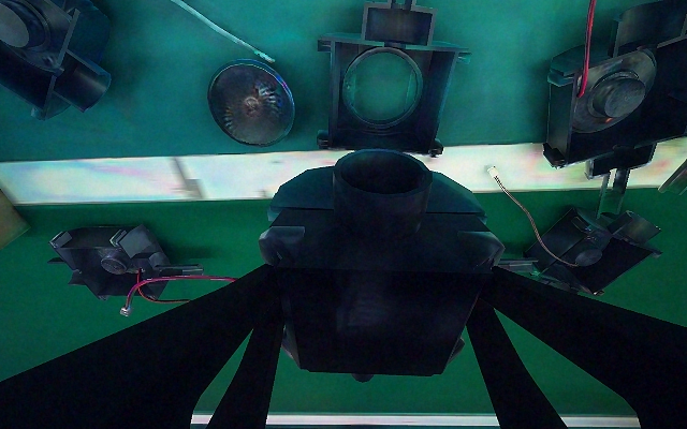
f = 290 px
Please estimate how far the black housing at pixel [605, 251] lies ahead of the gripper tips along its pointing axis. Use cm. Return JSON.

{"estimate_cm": 11.8}

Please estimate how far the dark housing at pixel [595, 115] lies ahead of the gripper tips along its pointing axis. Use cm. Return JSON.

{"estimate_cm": 9.2}

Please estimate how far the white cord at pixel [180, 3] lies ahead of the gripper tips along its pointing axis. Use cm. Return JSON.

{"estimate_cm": 9.7}

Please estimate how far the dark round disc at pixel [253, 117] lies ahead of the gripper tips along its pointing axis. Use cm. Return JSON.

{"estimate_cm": 9.6}

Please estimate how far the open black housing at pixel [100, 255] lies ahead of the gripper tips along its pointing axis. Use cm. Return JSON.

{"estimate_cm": 12.8}

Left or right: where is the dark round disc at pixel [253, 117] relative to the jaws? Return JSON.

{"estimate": "left"}

